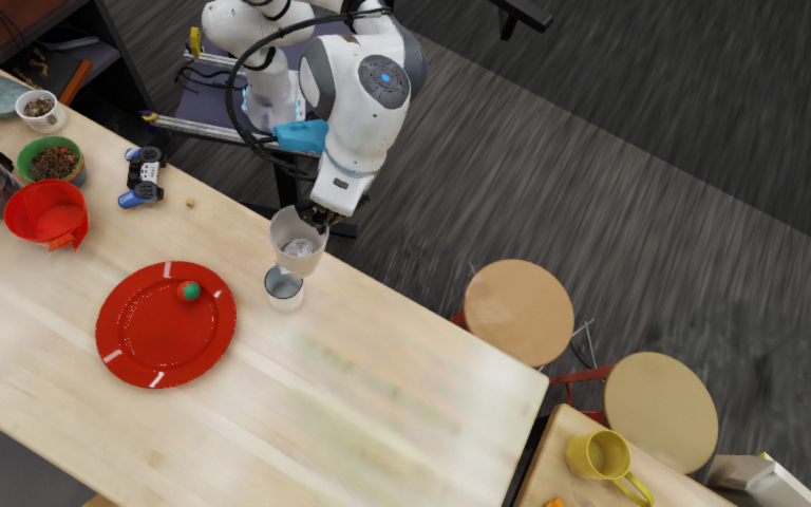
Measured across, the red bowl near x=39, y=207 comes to 0.162 metres.
